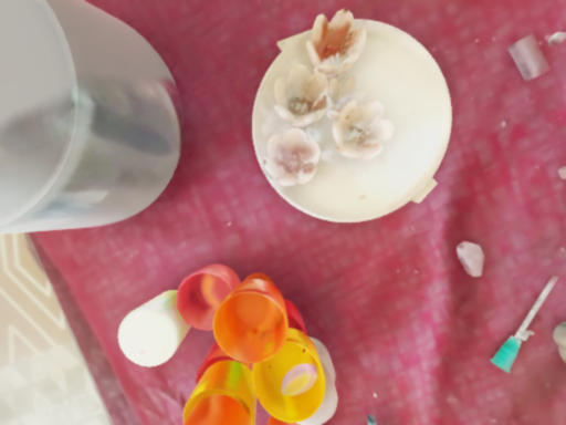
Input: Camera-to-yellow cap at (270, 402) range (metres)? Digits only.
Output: 0.072
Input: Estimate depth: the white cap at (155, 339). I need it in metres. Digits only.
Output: 0.078
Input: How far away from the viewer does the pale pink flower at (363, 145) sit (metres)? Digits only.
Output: 0.082
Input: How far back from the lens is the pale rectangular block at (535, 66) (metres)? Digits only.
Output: 0.081
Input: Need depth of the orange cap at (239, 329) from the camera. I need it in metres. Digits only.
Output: 0.080
